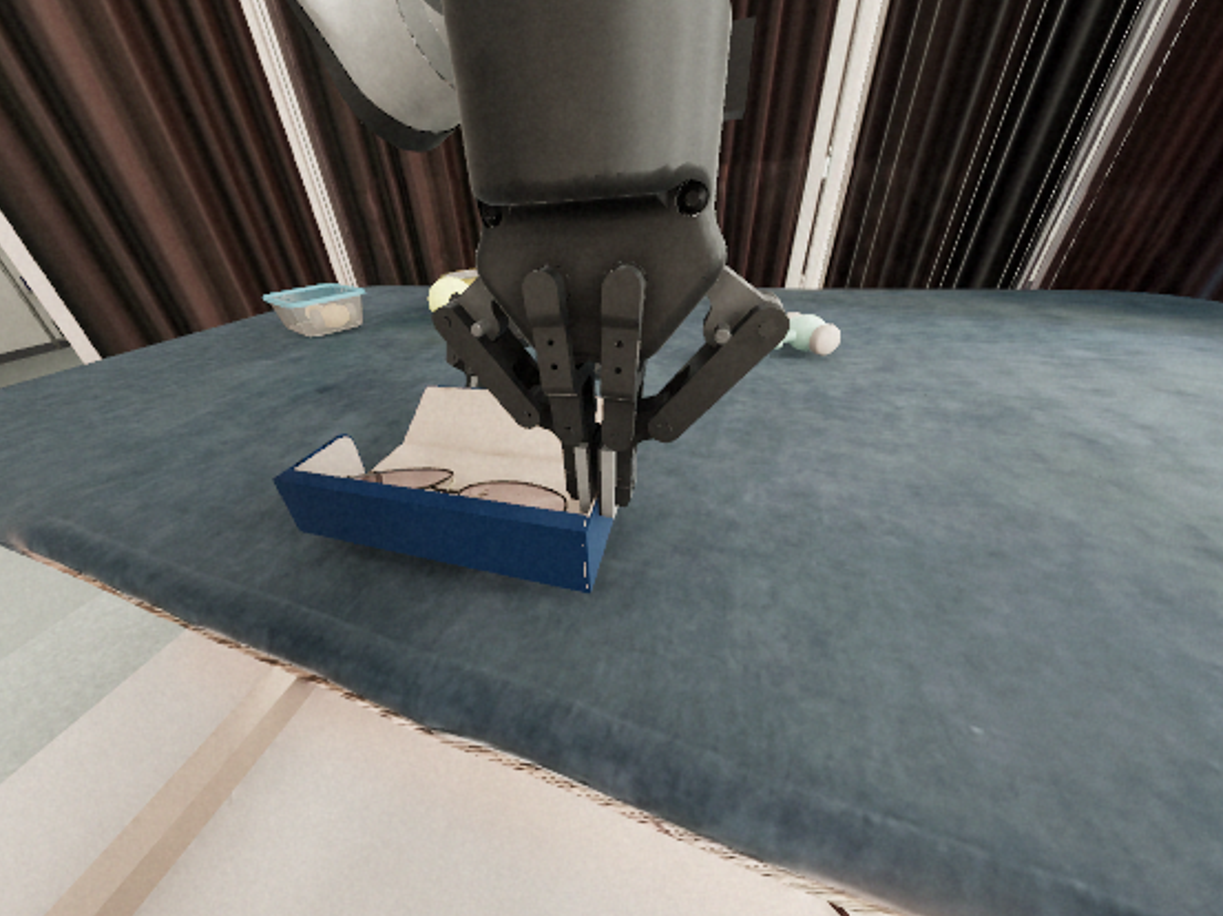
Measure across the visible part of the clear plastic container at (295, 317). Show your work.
True span ≈ 12.8 cm
Opposite edges: (283, 320), (362, 312)
Span in pixels = √((362 - 283)² + (320 - 312)²) = 79 px
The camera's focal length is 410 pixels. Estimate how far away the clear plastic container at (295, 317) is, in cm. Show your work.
Distance from the camera = focal length · true span / span in pixels = 410 · 12.8 / 79 = 66.4 cm
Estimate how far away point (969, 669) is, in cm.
16.1
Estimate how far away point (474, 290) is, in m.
0.155
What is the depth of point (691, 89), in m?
0.094
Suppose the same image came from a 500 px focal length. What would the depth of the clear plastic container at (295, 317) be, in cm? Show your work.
Distance from the camera = focal length · true span / span in pixels = 500 · 12.8 / 79 = 81.0 cm
